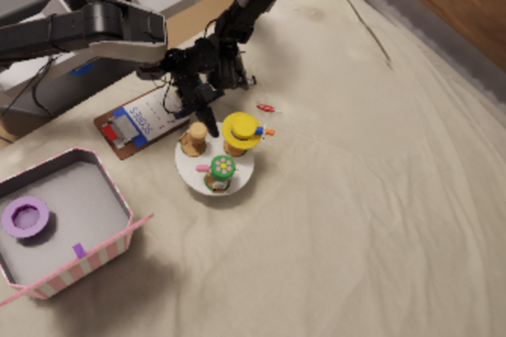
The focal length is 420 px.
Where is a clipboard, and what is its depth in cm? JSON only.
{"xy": [114, 133], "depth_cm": 96.6}
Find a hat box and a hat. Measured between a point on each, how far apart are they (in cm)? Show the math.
Hat box: pixel (74, 227), depth ~ 81.2 cm
Hat: pixel (18, 219), depth ~ 77.0 cm
Difference in the image plane ~ 8.6 cm
Depth difference = 81.2 - 77.0 = 4.2 cm
Distance = sqrt(difference in the image plane**2 + depth difference**2) = sqrt(8.6**2 + 4.2**2) = 9.6 cm
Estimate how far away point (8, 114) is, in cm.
111.5
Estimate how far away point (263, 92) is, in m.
1.173
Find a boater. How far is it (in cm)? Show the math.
Pixel: (239, 126)
Edges: (227, 116), (256, 145)
Span in the image = sqrt((256 - 227)**2 + (145 - 116)**2) = 41 px
True span ~ 8.8 cm
Distance = focal length * true span / span in the image = 420 * 8.8 / 41 = 90.1 cm
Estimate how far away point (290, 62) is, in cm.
125.2
